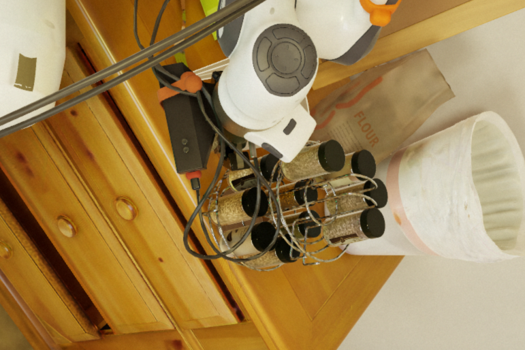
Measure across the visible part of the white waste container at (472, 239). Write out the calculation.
Physical size ≈ 22.4 cm
Opposite edges: (444, 130), (477, 262)
Size in the image = √((477 − 444)² + (262 − 130)²) = 136 px
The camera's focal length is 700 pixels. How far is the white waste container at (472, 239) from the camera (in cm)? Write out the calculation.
Distance = focal length × physical size ÷ size in the image = 700 × 22.4 ÷ 136 = 115.3 cm
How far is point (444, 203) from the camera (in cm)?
108.5
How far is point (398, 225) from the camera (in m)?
1.171
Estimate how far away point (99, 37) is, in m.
0.984
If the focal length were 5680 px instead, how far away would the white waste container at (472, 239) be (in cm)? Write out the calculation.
Distance = focal length × physical size ÷ size in the image = 5680 × 22.4 ÷ 136 = 935.5 cm
